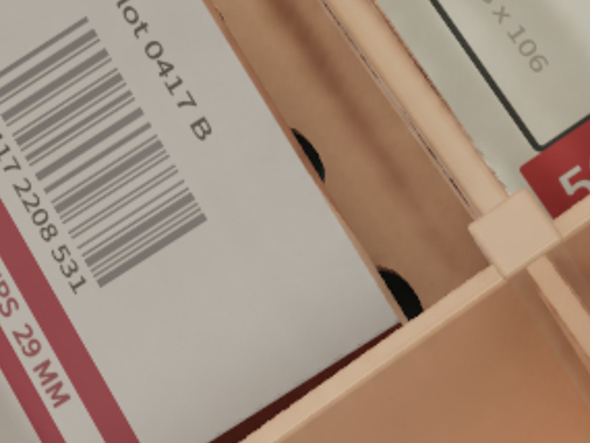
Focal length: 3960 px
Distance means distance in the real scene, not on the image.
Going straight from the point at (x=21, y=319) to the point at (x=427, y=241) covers 5.2 centimetres.
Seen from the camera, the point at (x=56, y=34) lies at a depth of 47.9 centimetres.
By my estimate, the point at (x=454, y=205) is 48.6 centimetres from the camera.
